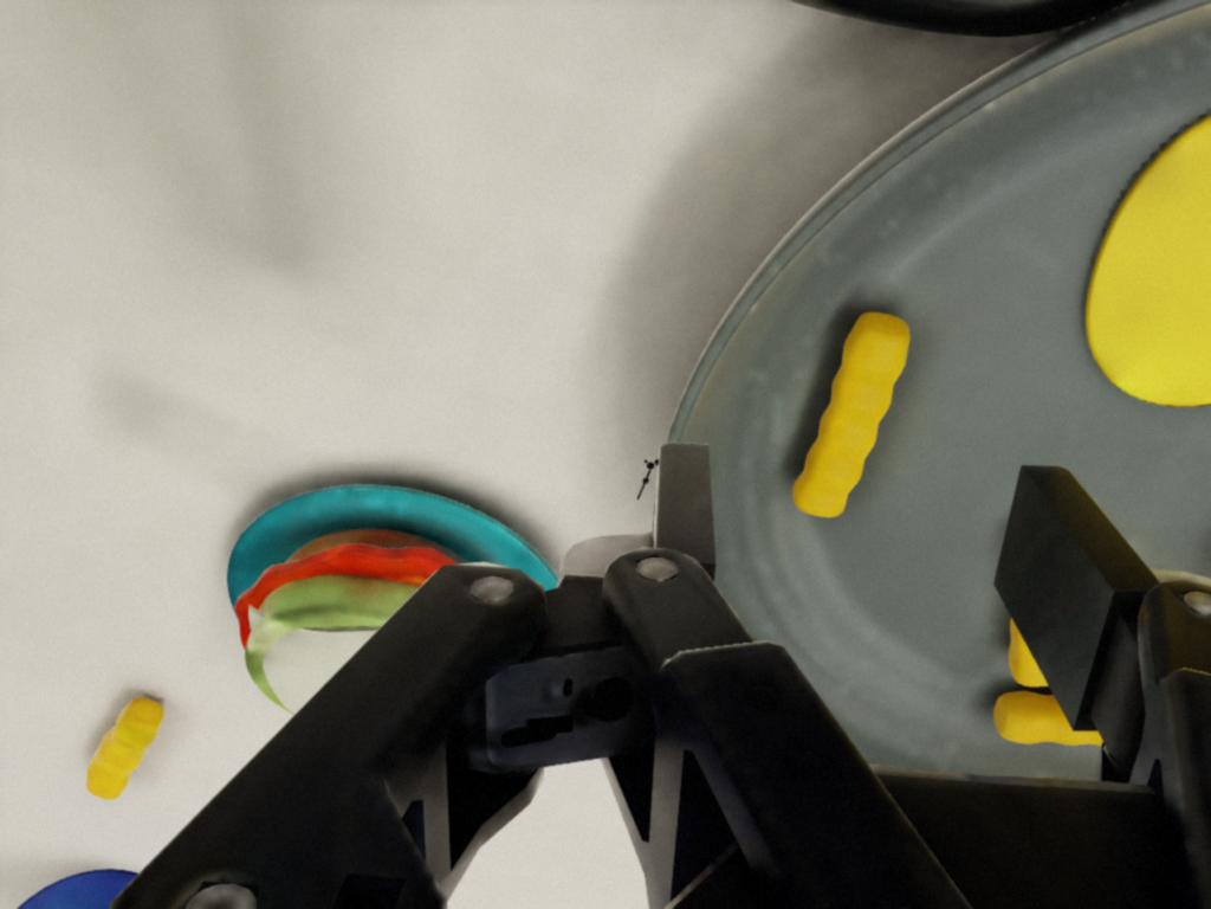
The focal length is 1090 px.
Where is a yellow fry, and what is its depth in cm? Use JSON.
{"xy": [854, 406], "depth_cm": 23.9}
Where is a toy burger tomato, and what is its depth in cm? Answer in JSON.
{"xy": [382, 559], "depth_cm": 27.7}
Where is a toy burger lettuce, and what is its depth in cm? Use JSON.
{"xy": [323, 592], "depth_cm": 27.8}
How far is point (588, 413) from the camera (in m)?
0.27
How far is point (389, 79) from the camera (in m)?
0.22
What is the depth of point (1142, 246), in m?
0.22
